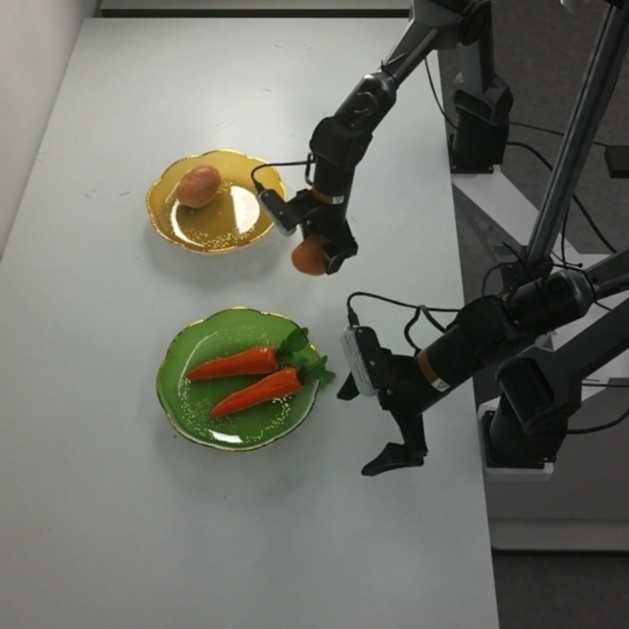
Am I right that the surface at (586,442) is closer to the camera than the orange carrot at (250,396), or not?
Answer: no
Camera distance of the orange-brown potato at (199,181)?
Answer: 1.34 metres
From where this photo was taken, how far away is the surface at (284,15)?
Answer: 1.76 metres
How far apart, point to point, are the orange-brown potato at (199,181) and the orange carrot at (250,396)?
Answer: 0.43 metres
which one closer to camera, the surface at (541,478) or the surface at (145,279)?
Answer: the surface at (541,478)
